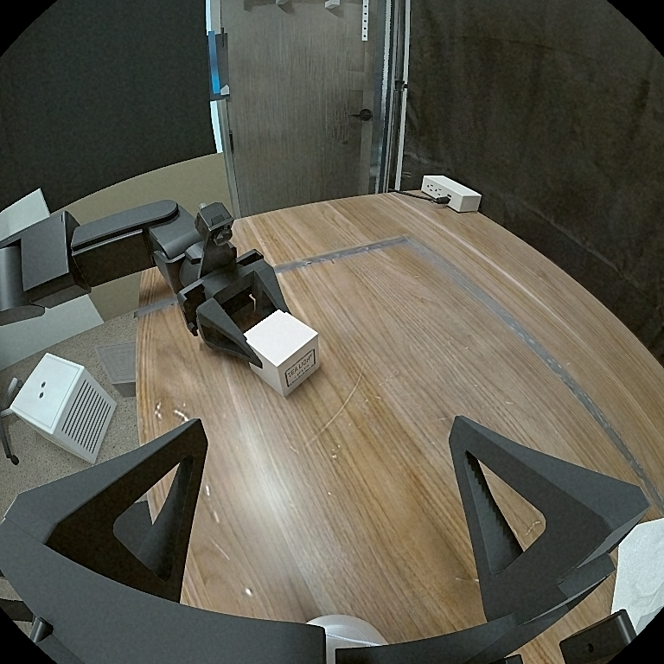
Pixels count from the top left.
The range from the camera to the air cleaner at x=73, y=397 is 88 centimetres.
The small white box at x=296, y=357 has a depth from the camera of 26 centimetres.
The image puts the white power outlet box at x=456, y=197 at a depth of 58 centimetres.
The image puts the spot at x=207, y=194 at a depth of 144 centimetres.
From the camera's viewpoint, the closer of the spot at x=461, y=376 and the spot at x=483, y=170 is the spot at x=461, y=376.
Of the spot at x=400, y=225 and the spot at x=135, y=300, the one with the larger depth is the spot at x=135, y=300.
